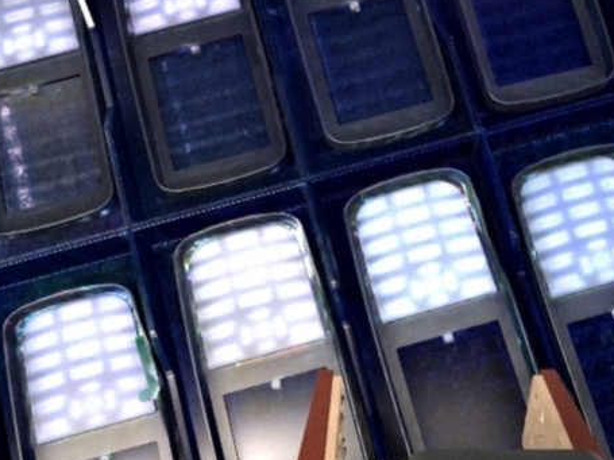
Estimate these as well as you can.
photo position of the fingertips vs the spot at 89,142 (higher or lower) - lower
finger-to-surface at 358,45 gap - 158 mm
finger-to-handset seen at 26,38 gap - 221 mm
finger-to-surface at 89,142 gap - 175 mm
